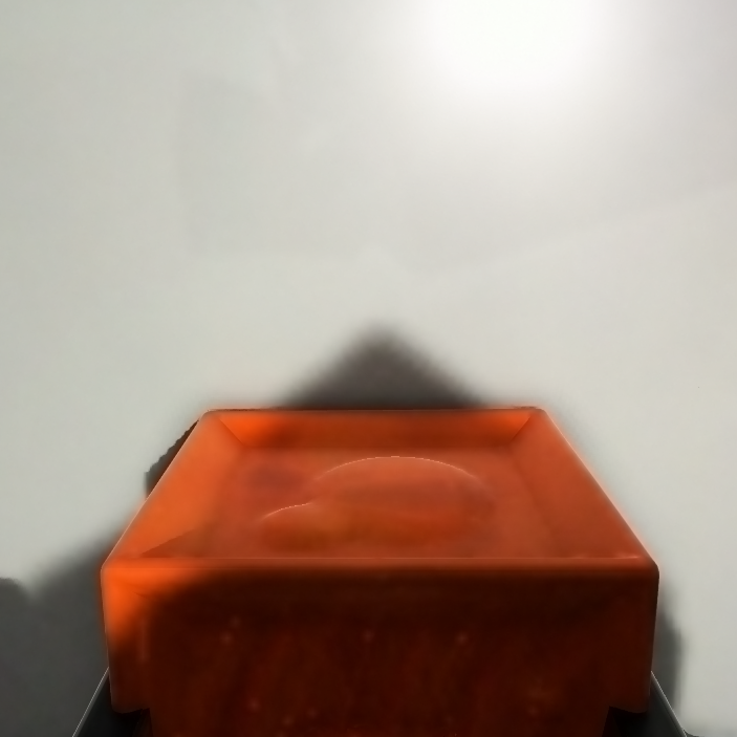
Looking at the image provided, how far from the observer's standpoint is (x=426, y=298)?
0.127m

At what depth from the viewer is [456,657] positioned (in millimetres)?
85

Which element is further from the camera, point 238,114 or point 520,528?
point 238,114

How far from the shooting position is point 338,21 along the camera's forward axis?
0.386 feet

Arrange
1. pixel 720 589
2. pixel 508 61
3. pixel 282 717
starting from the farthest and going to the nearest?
pixel 720 589 > pixel 508 61 > pixel 282 717

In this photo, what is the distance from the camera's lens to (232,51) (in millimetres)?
119

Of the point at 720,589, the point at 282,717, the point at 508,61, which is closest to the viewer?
the point at 282,717

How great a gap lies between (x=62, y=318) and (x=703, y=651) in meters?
0.118

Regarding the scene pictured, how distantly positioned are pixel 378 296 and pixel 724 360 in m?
0.054

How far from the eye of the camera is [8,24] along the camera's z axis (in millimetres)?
118

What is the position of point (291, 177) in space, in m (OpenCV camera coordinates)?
(-0.011, -0.028, 0.123)

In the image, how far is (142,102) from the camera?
12.0 centimetres

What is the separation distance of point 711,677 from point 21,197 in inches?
5.34

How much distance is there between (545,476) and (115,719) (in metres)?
0.057

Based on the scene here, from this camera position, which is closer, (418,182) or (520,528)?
(520,528)

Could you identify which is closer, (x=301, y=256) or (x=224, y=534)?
(x=224, y=534)

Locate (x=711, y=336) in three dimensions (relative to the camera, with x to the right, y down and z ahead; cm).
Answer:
(5.3, -0.5, 12.9)

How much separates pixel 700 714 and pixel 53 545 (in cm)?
11.3

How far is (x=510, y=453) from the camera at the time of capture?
0.121 metres

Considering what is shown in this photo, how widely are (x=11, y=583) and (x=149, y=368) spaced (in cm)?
4.4

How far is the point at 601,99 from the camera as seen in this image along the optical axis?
12.0cm

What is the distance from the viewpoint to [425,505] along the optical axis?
98 millimetres

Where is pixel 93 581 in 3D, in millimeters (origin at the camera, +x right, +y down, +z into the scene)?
(-45, 35, 139)
